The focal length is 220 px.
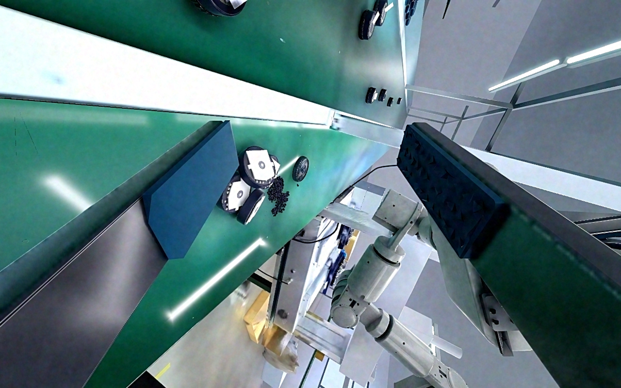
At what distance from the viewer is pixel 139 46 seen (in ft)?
0.489

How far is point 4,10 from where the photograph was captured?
97mm

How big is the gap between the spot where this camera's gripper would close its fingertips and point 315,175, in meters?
0.484

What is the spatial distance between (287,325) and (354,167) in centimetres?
85.6

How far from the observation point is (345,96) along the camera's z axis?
58.5 centimetres

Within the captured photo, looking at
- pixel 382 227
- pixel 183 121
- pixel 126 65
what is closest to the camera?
pixel 126 65

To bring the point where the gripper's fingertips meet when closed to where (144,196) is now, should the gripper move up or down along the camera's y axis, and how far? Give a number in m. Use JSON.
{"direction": "down", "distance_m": 0.021}

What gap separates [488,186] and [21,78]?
0.198 meters

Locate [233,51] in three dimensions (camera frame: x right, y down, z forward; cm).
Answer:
(-7.7, -14.2, 21.8)

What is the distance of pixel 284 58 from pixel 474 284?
332mm

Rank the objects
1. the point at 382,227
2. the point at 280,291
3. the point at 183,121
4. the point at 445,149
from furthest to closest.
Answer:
the point at 280,291, the point at 382,227, the point at 183,121, the point at 445,149

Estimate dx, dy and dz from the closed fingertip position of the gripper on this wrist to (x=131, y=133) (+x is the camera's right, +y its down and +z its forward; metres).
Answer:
(-0.133, -0.023, 0.066)

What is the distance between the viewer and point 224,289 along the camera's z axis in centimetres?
35.6

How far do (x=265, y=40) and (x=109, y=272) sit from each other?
28.7cm

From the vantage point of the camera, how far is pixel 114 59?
0.135 m

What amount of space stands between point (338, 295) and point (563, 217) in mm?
528

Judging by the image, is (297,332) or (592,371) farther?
(297,332)

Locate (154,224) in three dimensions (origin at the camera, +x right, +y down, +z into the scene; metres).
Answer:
(-0.034, 0.007, 0.048)

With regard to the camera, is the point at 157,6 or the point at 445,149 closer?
the point at 445,149

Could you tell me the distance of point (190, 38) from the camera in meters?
0.177

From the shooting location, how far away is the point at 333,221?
104.3 centimetres

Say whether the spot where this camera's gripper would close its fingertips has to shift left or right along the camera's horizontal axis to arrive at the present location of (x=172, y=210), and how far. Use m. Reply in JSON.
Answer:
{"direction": "left", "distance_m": 0.035}

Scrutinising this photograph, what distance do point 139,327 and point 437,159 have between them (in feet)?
1.007

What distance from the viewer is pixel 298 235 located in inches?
35.49

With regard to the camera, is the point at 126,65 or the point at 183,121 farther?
the point at 183,121

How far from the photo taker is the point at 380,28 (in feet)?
2.179

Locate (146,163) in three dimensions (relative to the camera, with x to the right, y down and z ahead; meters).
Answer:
(-0.132, -0.025, 0.175)
